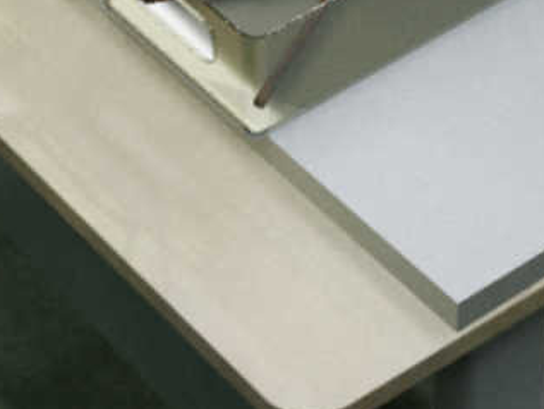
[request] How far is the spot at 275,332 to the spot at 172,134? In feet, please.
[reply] 0.5
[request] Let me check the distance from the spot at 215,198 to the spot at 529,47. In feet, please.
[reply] 0.7
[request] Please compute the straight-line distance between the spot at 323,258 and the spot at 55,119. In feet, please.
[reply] 0.6
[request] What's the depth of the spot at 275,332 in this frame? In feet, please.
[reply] 4.8
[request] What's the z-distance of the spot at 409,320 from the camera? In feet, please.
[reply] 4.8
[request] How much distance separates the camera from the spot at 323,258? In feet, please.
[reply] 4.9
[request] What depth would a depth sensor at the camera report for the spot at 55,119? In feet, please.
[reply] 5.2
